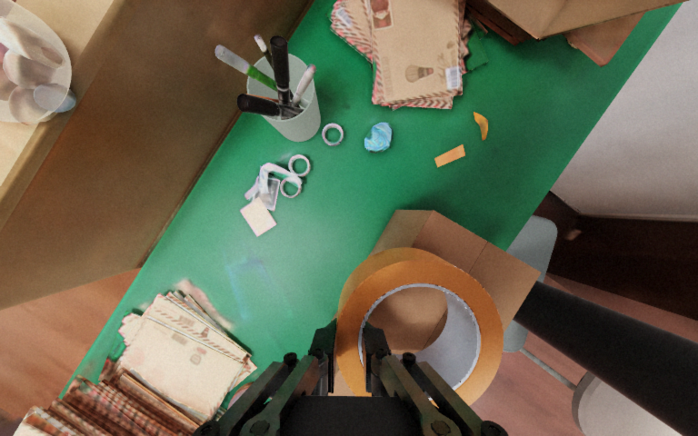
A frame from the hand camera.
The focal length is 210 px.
The spot at (62, 35) lies at roughly 16.5 centimetres from the camera.
Along the camera's viewing axis, the spot at (581, 57) is 34.7 centimetres out.
Depth-wise, the spot at (311, 23) exceeds the spot at (435, 280) by 20.5 centimetres.
The spot at (152, 83) is at a depth of 22.1 centimetres.
distance from the spot at (581, 57) to the spot at (311, 23) is roughly 44.4 centimetres
Measured point to point, the spot at (435, 280) and the spot at (598, 175) are 117.0 centimetres apart.
The direct distance between the spot at (62, 35) and the spot at (152, 83) works out to 5.9 centimetres.
